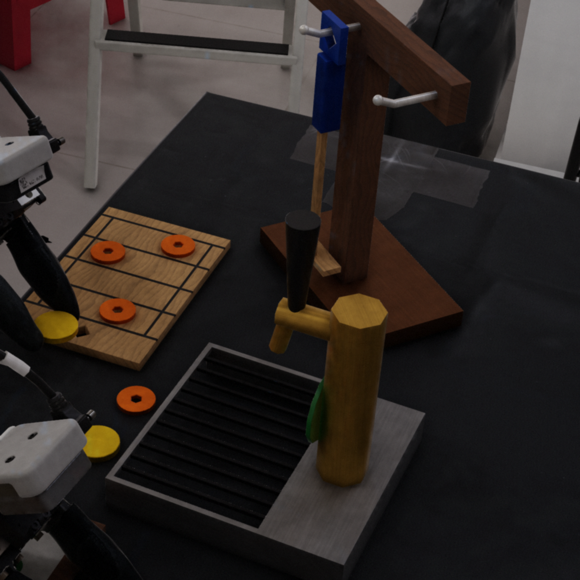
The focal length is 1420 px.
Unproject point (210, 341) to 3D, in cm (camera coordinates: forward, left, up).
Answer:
(100.7, 5.6, -3.6)

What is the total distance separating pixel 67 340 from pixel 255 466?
0.501ft

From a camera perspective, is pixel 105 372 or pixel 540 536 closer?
pixel 540 536

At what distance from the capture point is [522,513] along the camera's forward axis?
2.924 feet

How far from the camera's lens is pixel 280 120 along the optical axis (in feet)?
4.11

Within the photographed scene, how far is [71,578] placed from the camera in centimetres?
82.5

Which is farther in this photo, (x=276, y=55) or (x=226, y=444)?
(x=276, y=55)

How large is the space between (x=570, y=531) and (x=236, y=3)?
196.0 centimetres

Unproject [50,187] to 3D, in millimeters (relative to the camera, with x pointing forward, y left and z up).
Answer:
(2489, 420, 179)

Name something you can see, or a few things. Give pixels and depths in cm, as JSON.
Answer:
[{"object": "beer tap", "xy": [331, 476], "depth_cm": 86.3}, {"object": "yellow disc", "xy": [52, 329], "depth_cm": 94.7}, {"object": "orange disc", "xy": [125, 395], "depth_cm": 95.1}]

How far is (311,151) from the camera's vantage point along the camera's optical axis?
47.79 inches

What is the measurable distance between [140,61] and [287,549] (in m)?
2.15

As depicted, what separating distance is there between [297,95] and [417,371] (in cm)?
148.0

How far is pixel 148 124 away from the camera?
8.788ft

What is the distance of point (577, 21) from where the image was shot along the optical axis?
2313 millimetres

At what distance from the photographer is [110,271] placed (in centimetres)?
105.2

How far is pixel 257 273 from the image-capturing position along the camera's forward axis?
107.2 cm
